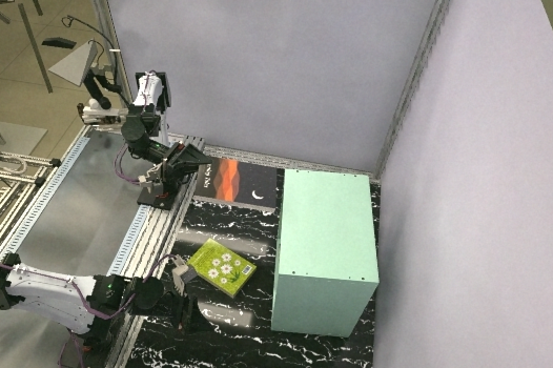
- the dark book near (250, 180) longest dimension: 21 cm.
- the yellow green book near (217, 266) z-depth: 138 cm.
